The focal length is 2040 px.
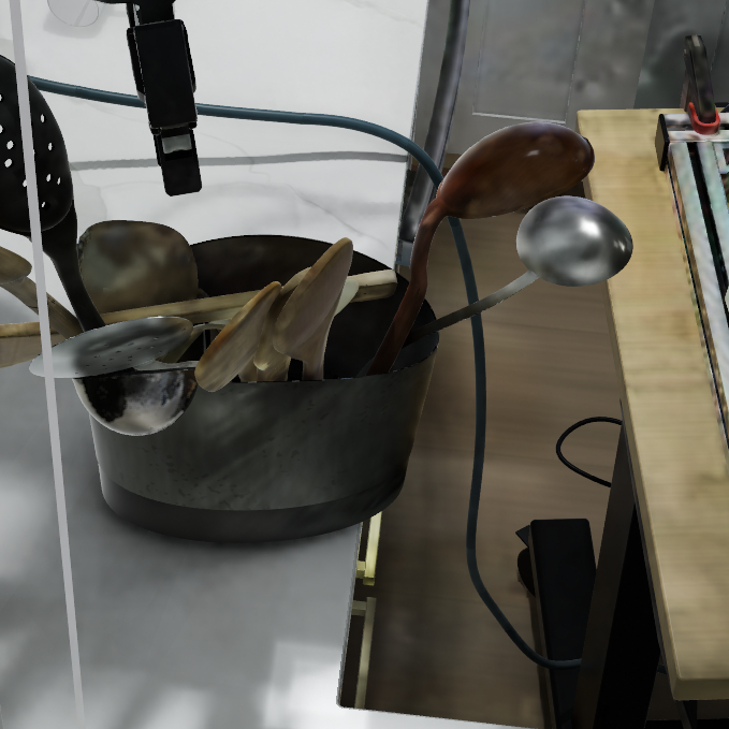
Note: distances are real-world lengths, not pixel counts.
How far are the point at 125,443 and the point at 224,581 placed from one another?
0.109 m

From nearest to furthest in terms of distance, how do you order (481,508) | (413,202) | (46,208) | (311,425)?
1. (46,208)
2. (311,425)
3. (413,202)
4. (481,508)

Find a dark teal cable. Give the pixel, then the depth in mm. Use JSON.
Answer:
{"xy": [476, 476], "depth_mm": 1741}

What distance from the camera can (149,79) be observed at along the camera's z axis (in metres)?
1.149

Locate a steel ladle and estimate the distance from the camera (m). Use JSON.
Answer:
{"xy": [560, 257], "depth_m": 1.066}

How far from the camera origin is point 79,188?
57.04 inches

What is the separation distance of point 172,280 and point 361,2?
485mm

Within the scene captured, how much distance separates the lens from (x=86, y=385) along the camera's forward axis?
101.6 cm

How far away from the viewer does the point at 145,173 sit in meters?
1.463

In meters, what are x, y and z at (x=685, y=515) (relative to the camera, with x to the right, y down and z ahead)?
(0.239, 0.113, 1.520)

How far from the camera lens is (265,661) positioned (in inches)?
46.86

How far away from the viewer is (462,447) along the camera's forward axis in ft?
8.196

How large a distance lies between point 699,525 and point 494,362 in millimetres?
1091

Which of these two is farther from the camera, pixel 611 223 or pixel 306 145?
pixel 306 145

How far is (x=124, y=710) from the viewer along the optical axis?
3.817 feet

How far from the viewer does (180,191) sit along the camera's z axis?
3.919 ft

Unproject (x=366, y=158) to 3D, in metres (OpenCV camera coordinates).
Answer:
(0.002, -0.151, 1.486)

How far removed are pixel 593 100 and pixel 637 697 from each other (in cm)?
94.0

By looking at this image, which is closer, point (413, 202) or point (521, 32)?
point (413, 202)
